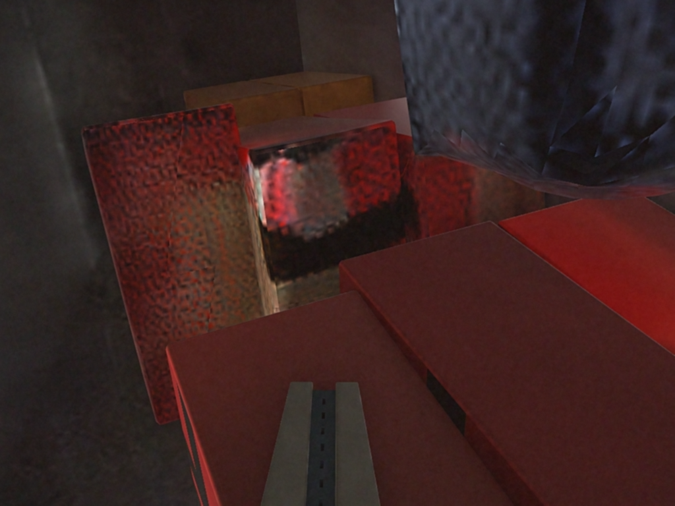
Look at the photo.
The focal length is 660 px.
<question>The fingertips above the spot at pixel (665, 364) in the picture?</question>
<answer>No.</answer>
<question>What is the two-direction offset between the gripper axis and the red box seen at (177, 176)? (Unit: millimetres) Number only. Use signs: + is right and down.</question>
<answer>[-59, -8]</answer>
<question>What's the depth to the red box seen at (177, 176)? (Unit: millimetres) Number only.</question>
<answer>253</answer>
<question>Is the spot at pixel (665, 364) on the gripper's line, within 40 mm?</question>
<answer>No.</answer>
